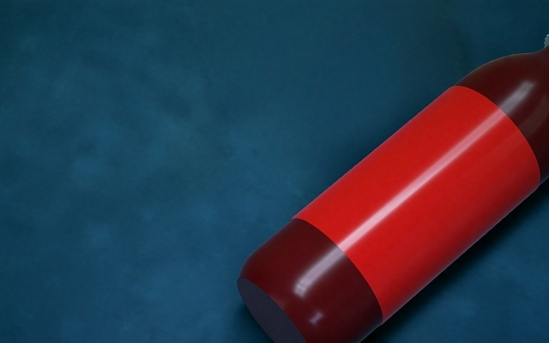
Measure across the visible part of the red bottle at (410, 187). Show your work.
True size ≈ 4.8 cm
Endpoints: (377, 147), (464, 251)
Size in the image = √((464 - 377)² + (251 - 147)²) = 136 px
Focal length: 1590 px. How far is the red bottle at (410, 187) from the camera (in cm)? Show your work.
Distance from the camera = focal length · true size / size in the image = 1590 · 4.8 / 136 = 56.1 cm
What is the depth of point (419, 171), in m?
0.546
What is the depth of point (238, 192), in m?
0.603
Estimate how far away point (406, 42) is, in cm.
63.5
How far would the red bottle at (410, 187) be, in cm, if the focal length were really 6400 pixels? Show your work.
Distance from the camera = focal length · true size / size in the image = 6400 · 4.8 / 136 = 225.9 cm
